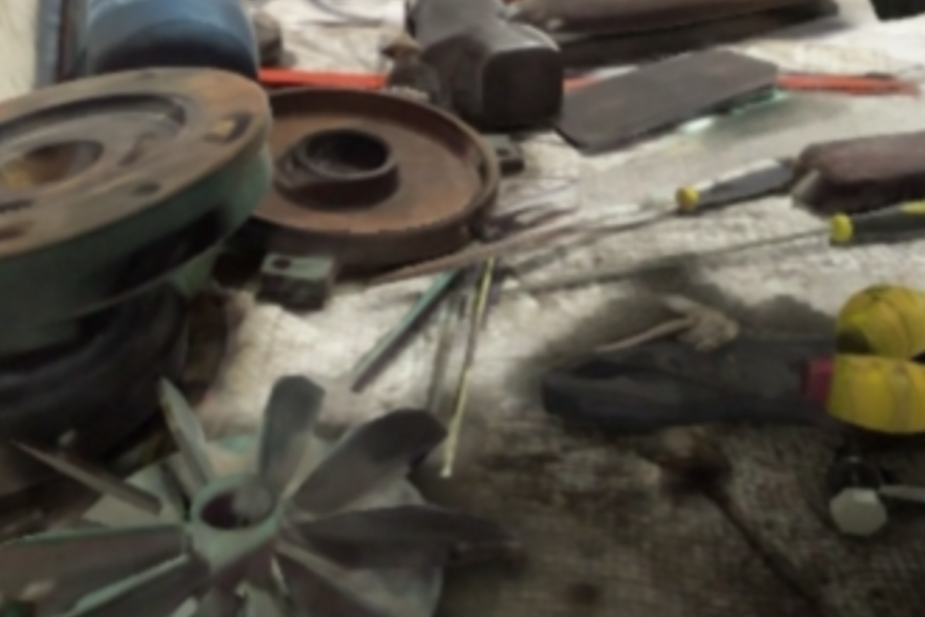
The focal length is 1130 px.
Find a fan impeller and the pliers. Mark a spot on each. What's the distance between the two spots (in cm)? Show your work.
Fan impeller: at (197, 537), depth ≈ 22.4 cm
Pliers: at (867, 326), depth ≈ 29.1 cm
Difference across the image ≈ 16.1 cm
Depth difference = 29.1 - 22.4 = 6.7 cm
Straight-line distance = √(difference across the image² + depth difference²) = √(16.1² + 6.7²) = 17.4 cm
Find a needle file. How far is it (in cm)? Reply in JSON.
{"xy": [727, 189], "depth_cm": 37.9}
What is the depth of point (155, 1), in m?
0.415
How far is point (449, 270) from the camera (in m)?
0.339
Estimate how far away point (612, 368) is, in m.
0.290
